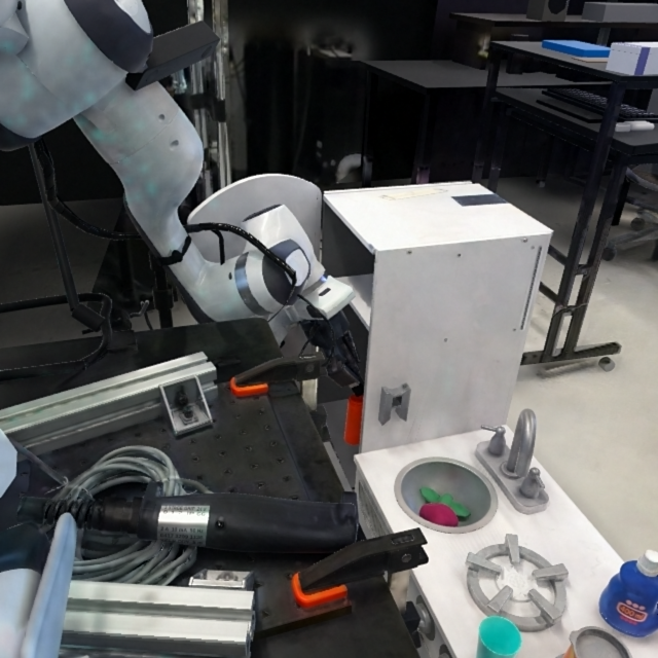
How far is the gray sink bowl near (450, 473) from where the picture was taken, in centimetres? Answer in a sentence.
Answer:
It's about 106.1 cm away.
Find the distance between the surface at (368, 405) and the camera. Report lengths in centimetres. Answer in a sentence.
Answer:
The surface at (368, 405) sits about 101.9 cm away.
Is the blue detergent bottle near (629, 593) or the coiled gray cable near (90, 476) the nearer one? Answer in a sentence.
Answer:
That would be the coiled gray cable.
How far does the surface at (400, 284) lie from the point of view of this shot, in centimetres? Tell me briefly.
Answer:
Around 91.4 cm.
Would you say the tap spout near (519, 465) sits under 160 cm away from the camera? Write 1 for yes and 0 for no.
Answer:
1
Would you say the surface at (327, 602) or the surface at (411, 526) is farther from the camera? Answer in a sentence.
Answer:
The surface at (411, 526) is further away.
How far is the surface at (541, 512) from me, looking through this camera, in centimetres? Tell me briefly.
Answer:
About 96.9 cm.
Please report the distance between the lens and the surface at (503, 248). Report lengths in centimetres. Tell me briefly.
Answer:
Maybe 93.9 cm.
